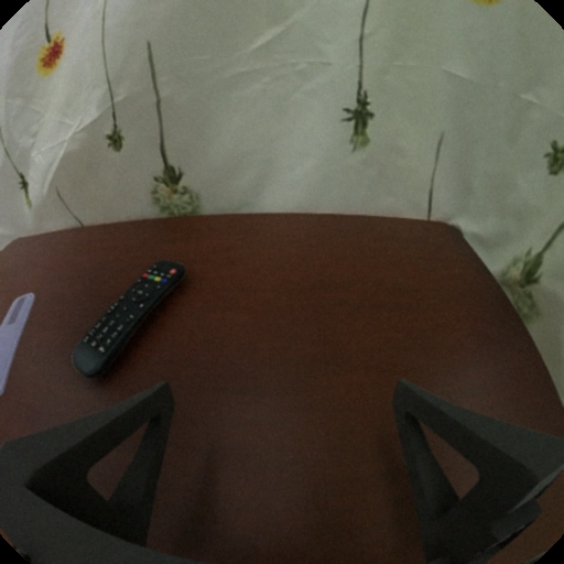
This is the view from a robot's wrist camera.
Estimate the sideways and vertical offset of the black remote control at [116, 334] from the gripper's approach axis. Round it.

Move 14 cm to the left and 2 cm down.

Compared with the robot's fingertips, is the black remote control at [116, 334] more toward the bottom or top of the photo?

The black remote control at [116, 334] is closer to the top edge than the robot's fingertips.

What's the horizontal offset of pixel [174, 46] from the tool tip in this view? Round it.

Approximately 12 cm to the left.

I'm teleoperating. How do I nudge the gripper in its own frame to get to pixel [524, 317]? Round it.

The TCP reaches pixel [524, 317] after a tool-frame translation of 29 cm to the right, 3 cm down and 11 cm forward.

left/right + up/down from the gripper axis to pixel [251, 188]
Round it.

The in-plane displacement from the gripper axis to pixel [251, 188] amounts to 4 cm to the left and 9 cm up.

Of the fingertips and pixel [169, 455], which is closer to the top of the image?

The fingertips are closer to the top edge than pixel [169, 455].

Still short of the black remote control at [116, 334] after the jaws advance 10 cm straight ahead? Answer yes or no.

no

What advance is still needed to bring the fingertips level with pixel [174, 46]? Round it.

That'd be 18 cm.

